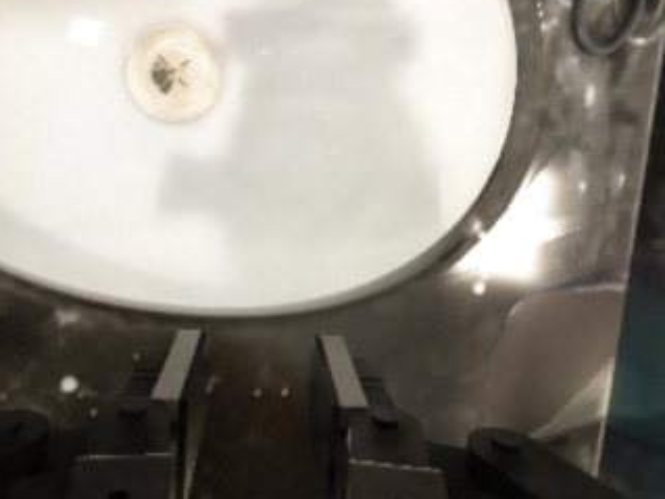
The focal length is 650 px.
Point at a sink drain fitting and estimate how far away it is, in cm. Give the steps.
Location: (188, 97)
Edges: (125, 72), (222, 72)
Size in the image = 222 - 125 = 97 px
Real size ≈ 5.7 cm
Depth = focal length × real size / size in the image = 650 × 5.7 / 97 = 38.2 cm
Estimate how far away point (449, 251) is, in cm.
31.8
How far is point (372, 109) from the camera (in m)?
0.391
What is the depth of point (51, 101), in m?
0.352
